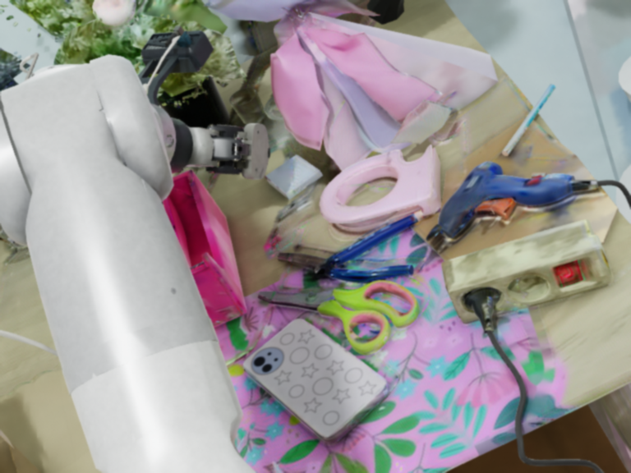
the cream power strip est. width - 66 mm
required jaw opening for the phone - 84 mm
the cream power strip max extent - 147 mm
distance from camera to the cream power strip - 1043 mm
